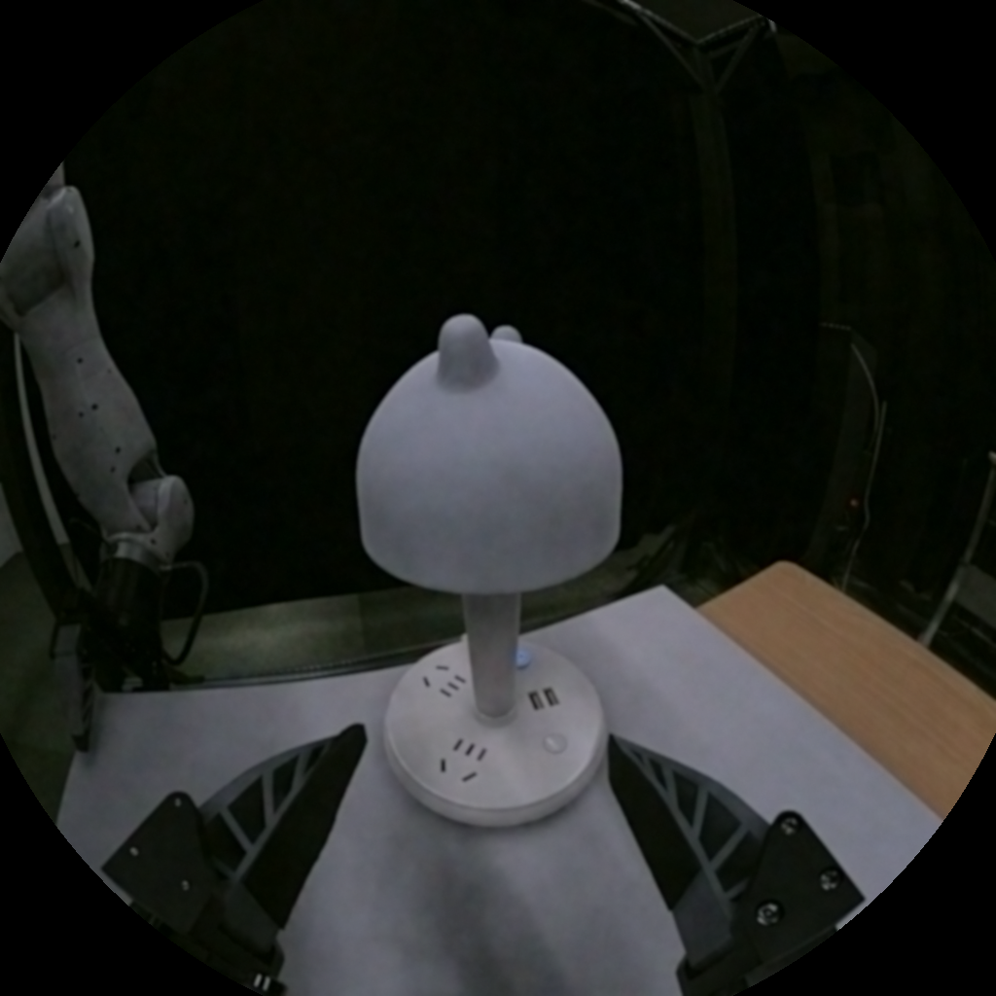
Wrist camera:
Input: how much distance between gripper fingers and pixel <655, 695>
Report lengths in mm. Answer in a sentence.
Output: The distance from the fingertips to pixel <655, 695> is 157 mm.
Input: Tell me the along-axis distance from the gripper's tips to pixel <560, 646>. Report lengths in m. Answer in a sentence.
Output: The axial distance from the jaws to pixel <560, 646> is 0.153 m.
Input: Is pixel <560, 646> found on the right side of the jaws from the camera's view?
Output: yes
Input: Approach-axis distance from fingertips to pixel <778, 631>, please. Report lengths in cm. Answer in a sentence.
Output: Measured along the approach axis, the fingertips are short of pixel <778, 631> by 16.6 cm.
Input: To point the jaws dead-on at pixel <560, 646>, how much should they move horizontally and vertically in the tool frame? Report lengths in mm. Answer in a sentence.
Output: The sideways and vertical offset from the gripper's axis to pixel <560, 646> is 50 mm to the right and 37 mm down.
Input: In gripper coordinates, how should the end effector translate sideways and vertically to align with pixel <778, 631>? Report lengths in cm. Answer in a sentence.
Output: To line the gripper up with pixel <778, 631> in its own frame, it should move 26.8 cm to the right and 5.6 cm down.
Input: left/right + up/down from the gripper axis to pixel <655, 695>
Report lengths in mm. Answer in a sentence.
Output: To line the gripper up with pixel <655, 695> in its own frame, it should move 106 mm to the right and 53 mm down.
